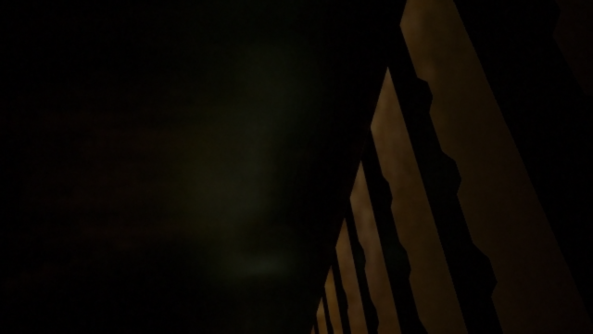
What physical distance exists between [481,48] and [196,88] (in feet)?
0.70

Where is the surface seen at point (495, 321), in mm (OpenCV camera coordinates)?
(92, 72, 259)

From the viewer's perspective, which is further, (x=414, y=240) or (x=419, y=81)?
(x=414, y=240)

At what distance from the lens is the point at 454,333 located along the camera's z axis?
307 mm

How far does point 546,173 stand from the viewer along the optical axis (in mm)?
210

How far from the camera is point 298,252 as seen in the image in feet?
2.12

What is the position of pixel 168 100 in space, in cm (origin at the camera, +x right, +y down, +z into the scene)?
(-9.4, -4.8, 40.6)

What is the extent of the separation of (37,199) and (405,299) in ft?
1.07

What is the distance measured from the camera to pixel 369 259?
0.48 metres

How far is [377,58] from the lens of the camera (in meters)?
0.40

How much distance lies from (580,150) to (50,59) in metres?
0.31

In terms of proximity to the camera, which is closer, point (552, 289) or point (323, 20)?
point (552, 289)

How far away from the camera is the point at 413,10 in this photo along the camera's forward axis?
1.110 feet

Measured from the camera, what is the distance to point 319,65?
15.57 inches

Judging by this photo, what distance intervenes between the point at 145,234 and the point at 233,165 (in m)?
0.14

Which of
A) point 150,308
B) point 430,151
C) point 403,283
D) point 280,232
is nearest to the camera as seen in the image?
point 430,151

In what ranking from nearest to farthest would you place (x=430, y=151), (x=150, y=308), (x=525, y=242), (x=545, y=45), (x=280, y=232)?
(x=545, y=45) < (x=525, y=242) < (x=430, y=151) < (x=280, y=232) < (x=150, y=308)

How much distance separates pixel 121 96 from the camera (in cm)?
39.6

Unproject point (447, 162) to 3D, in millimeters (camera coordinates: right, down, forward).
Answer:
(82, -2, 301)

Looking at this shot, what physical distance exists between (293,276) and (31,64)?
42.8 cm

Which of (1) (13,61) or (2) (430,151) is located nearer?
(2) (430,151)

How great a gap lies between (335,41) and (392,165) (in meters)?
0.10

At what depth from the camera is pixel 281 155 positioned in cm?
48.0
